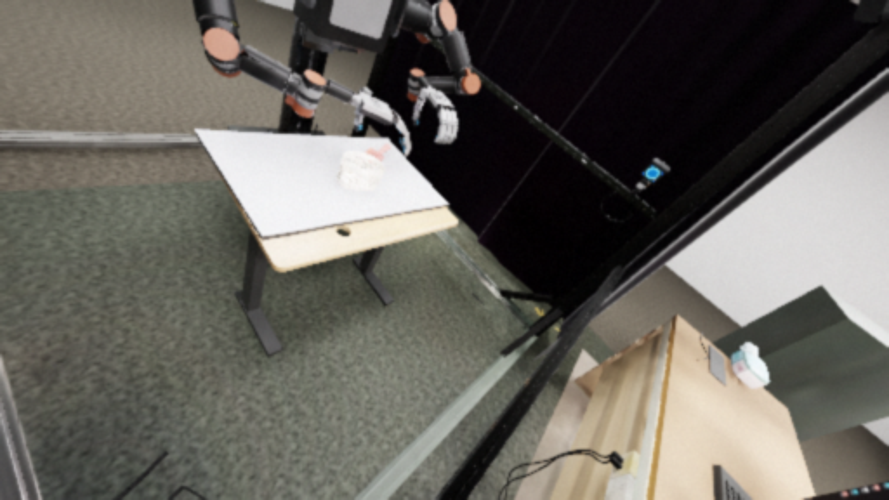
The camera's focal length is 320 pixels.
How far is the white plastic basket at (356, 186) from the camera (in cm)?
114.3
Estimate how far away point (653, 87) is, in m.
1.624
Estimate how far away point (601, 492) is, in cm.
100.2
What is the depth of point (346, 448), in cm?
122.3
